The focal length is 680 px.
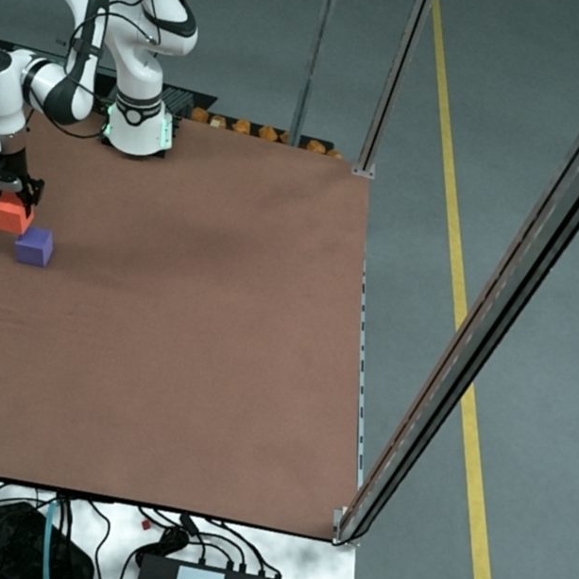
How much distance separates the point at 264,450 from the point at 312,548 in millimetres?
213

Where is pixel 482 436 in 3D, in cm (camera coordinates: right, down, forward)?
(69.7, 53.3, 244.0)

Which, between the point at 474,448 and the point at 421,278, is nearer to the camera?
the point at 474,448

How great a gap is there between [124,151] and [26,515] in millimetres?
1024

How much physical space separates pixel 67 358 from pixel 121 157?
68.0 centimetres

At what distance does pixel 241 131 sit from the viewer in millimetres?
3022

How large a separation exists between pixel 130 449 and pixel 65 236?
1.928 feet

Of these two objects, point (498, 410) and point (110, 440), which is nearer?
point (110, 440)

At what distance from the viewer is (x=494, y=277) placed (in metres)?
0.78

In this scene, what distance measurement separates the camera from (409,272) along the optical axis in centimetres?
295.2

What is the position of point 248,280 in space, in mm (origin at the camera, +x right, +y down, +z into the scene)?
(-98, -23, 1668)

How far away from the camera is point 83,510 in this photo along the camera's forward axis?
3.990 feet

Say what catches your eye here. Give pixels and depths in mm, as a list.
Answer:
- purple block (28, 250): 1525 mm
- orange block (8, 206): 1463 mm

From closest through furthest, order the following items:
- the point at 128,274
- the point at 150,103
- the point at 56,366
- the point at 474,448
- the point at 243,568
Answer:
the point at 243,568, the point at 56,366, the point at 128,274, the point at 150,103, the point at 474,448

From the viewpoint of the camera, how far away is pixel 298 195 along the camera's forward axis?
1926mm

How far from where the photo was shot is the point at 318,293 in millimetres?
1687

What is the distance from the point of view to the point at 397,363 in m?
2.59

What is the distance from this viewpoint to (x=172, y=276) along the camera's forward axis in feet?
5.33
